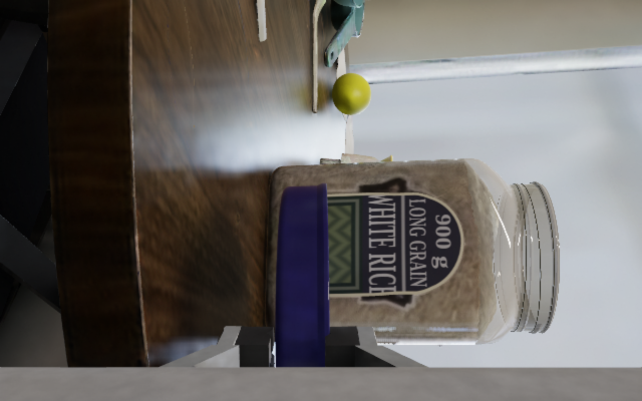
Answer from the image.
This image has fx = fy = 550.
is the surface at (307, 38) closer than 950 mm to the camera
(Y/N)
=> Y.
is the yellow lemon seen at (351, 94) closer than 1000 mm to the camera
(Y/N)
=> Y.
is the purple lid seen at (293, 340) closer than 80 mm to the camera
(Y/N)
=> N.
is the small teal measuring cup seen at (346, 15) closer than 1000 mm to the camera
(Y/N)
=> Y.
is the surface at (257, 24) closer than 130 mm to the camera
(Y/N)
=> N.
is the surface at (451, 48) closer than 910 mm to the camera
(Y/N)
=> N.
